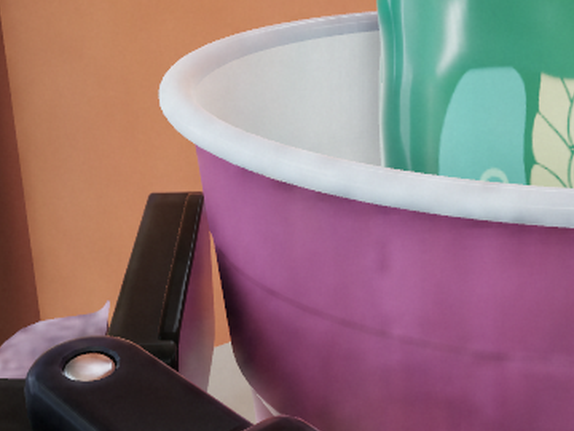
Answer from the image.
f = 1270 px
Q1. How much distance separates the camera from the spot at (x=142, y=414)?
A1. about 10.6 centimetres

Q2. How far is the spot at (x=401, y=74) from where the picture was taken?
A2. about 16.1 centimetres

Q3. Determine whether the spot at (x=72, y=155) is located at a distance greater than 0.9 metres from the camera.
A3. no

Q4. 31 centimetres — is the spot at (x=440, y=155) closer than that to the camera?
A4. yes

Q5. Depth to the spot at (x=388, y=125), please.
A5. about 16.3 centimetres

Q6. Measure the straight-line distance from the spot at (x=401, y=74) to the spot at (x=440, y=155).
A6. about 1.2 centimetres

